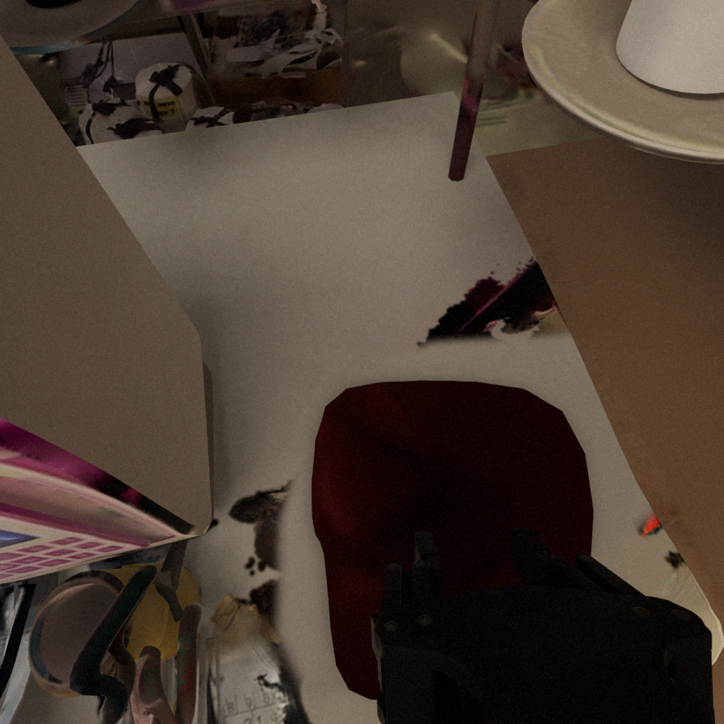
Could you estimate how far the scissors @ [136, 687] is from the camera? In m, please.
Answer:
~0.175 meters.
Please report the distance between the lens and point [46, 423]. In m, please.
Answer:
~0.100 meters.
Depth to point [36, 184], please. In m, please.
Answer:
~0.117 meters.
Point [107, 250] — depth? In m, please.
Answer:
~0.155 meters.
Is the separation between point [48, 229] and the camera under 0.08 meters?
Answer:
No.
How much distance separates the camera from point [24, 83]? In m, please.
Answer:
~0.121 meters.
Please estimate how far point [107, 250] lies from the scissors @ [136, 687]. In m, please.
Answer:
~0.181 meters.
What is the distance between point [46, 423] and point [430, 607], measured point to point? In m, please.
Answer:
~0.114 meters.
